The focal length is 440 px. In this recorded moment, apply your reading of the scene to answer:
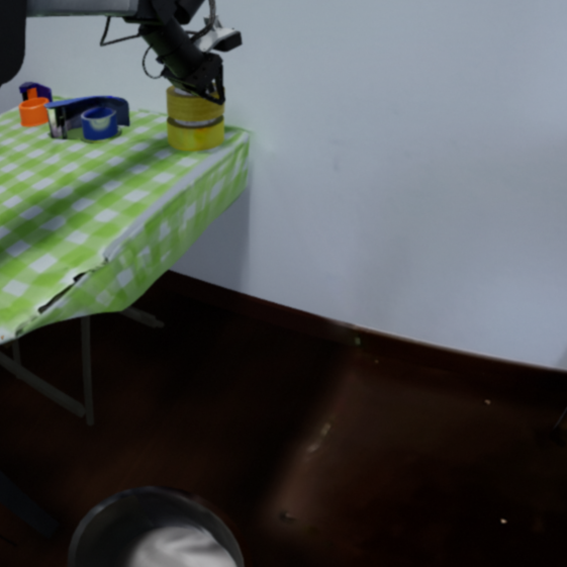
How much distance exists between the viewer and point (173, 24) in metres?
0.536

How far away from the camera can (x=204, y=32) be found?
22.34 inches

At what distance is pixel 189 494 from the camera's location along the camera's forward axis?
1.922ft

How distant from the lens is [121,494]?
571 millimetres

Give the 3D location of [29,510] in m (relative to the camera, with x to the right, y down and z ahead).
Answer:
(-0.439, 0.425, 0.622)

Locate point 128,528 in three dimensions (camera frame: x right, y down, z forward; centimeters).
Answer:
(-24.7, 41.0, 61.6)

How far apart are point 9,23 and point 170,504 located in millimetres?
662

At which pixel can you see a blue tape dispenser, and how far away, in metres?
(94, 113), 0.772 metres

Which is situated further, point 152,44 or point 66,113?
point 66,113

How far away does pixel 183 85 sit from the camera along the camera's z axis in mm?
632

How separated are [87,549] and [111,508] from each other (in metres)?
0.078

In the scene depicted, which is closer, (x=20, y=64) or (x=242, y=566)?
(x=20, y=64)

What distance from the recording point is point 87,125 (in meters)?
0.733

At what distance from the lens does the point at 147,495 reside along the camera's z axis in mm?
584

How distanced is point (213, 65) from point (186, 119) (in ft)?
0.412

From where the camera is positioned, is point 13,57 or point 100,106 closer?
point 13,57

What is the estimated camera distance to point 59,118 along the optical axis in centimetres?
74.3

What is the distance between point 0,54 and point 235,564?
29.20 inches
